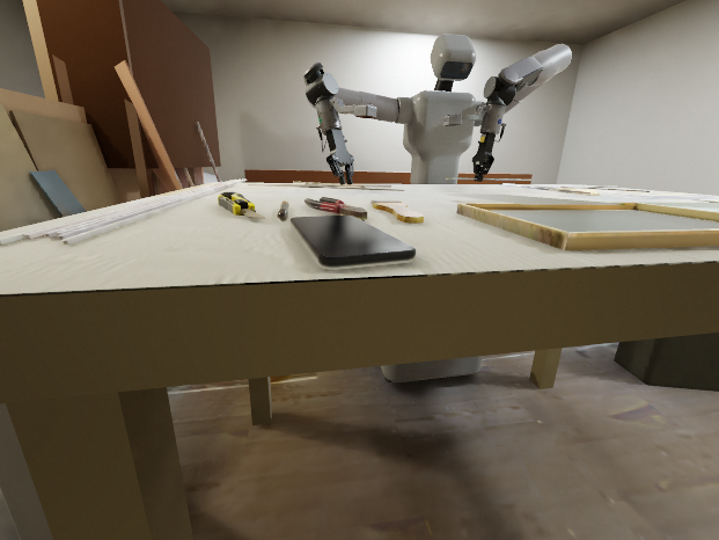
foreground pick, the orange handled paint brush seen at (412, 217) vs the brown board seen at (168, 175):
the orange handled paint brush
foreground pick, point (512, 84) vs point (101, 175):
point (512, 84)
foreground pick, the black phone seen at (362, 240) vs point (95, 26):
the black phone seen at (362, 240)
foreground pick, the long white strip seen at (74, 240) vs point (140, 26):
the long white strip seen at (74, 240)
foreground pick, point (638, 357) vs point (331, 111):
point (331, 111)
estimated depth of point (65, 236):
10.8 inches
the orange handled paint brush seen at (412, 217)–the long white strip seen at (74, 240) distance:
13.4 inches
